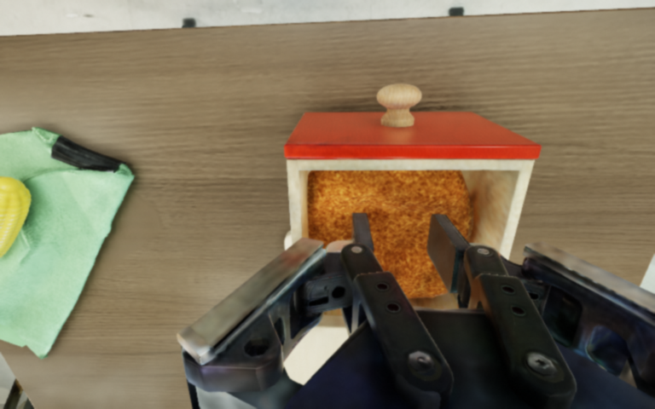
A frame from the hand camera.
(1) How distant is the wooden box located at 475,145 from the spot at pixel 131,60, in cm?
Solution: About 22.9 centimetres
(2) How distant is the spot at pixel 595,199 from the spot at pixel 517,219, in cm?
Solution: About 14.9 centimetres
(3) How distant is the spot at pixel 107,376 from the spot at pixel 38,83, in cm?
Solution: About 30.8 centimetres
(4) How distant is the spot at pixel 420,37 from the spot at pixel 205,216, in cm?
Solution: About 21.1 centimetres
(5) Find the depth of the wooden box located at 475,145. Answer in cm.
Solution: About 14.5 centimetres
